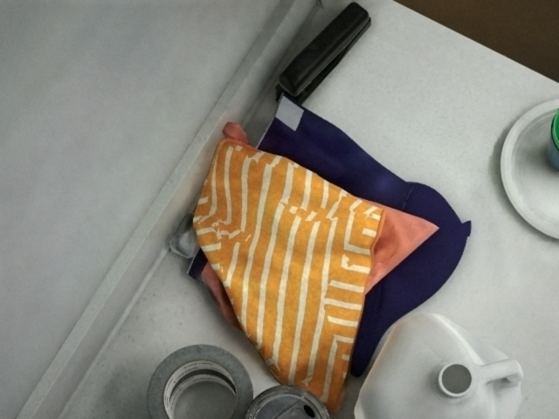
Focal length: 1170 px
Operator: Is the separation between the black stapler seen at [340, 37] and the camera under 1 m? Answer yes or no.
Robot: No
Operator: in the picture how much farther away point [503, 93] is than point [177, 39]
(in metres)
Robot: Around 0.34 m
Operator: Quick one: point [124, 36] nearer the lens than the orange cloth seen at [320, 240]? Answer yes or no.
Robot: Yes
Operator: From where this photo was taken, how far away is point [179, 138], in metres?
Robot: Around 1.27 m
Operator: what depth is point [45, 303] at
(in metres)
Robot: Around 1.13 m
